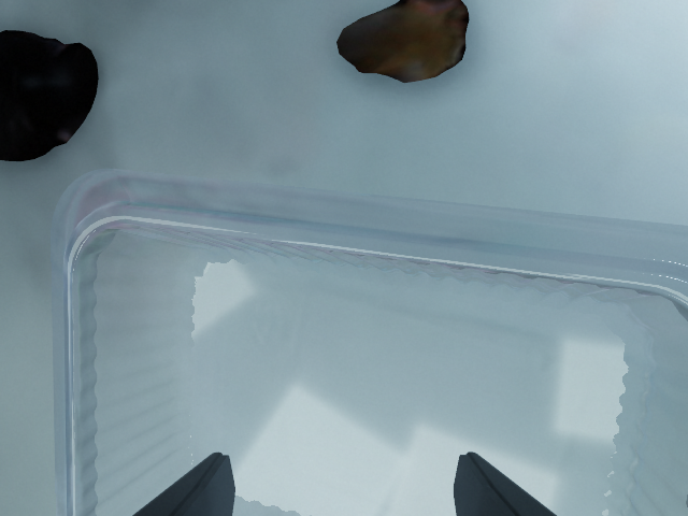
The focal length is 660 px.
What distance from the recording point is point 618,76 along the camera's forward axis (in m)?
0.18

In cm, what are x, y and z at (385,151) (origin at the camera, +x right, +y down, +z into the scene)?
(1.2, -3.2, 19.8)

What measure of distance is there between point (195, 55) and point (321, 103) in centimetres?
4.8

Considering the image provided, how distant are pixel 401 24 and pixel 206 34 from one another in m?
0.07

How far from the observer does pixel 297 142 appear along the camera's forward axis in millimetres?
207

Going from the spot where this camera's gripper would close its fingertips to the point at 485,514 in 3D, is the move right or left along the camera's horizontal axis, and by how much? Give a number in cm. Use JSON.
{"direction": "right", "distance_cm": 2.0}

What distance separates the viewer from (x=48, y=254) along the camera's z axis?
0.24m

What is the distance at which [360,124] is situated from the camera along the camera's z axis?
200mm

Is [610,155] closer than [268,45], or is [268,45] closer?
[610,155]

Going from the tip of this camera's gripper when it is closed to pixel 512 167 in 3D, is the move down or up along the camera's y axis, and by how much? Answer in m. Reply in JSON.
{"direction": "up", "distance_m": 0.062}

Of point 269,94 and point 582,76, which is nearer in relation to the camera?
point 582,76

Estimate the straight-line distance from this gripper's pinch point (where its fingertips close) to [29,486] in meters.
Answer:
0.18

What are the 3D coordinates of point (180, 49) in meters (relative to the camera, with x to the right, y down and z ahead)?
(-0.054, -0.069, 0.219)

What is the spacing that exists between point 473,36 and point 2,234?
182 mm

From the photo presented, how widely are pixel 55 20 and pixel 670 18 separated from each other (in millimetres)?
198

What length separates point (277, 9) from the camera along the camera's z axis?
0.21m

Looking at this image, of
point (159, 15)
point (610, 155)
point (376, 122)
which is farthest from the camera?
point (159, 15)

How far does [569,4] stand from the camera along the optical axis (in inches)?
7.06

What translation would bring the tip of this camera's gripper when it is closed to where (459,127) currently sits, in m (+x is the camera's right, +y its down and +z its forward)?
(0.033, -0.074, 0.076)

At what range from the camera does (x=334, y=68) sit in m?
0.20

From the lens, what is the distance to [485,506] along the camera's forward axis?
0.300 ft

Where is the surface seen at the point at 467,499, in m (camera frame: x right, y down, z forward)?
(0.019, 0.038, 0.104)

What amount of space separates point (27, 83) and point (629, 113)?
0.623 feet

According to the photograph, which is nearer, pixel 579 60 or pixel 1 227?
pixel 579 60

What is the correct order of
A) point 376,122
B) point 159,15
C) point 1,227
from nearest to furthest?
point 376,122, point 159,15, point 1,227

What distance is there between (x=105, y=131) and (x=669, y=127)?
0.580 feet

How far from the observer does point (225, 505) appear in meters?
0.11
